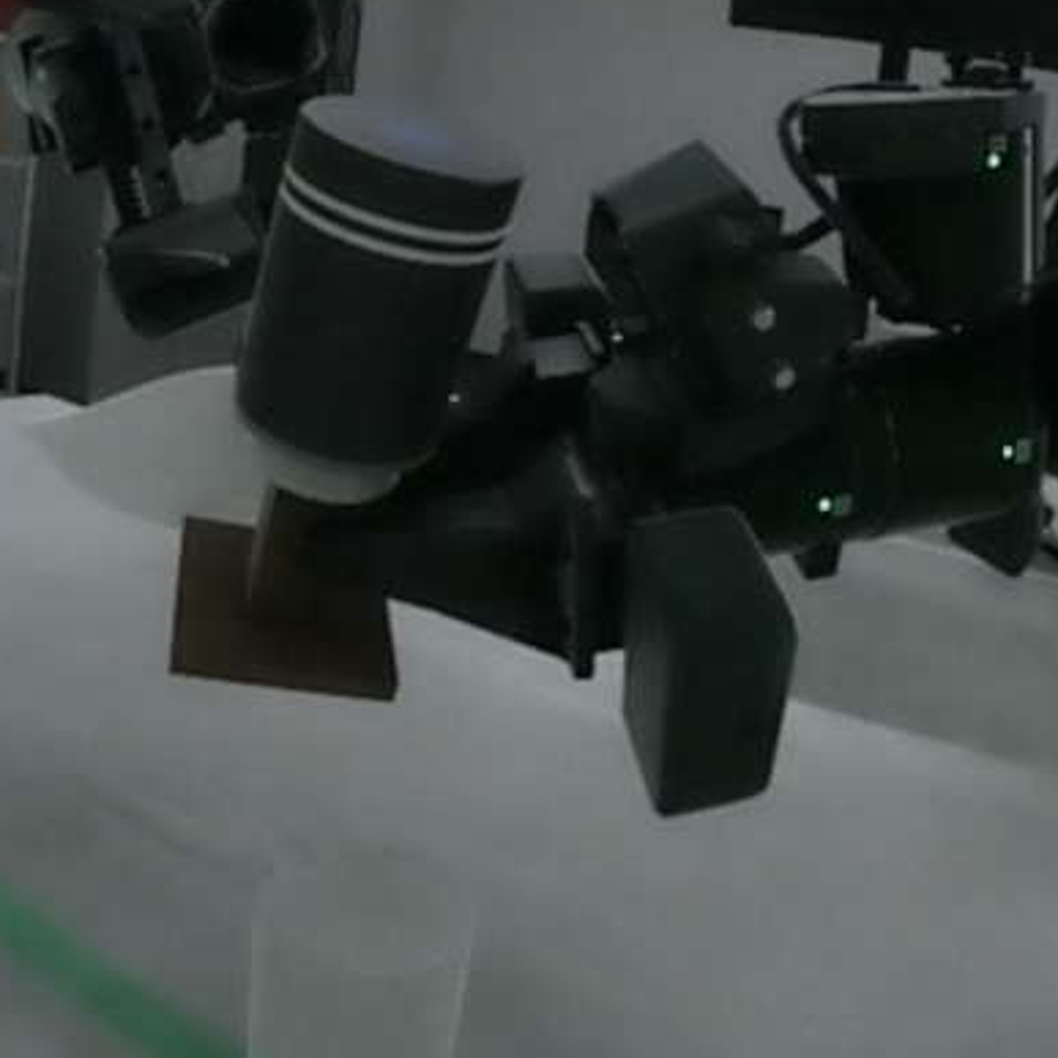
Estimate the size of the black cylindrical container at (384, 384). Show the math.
Physical size ≈ 8.5 cm
Opposite edges: (306, 464), (423, 112)
Apparent size = sqrt((423 - 306)^2 + (464 - 112)^2) = 371 px
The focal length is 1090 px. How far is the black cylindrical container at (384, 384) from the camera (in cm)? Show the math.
Distance = focal length * physical size / apparent size = 1090 * 8.5 / 371 = 25.0 cm
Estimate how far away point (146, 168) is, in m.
0.373
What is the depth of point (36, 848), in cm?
31.8
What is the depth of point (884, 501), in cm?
27.6
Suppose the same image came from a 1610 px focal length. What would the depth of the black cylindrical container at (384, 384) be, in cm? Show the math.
Distance = focal length * physical size / apparent size = 1610 * 8.5 / 371 = 36.9 cm
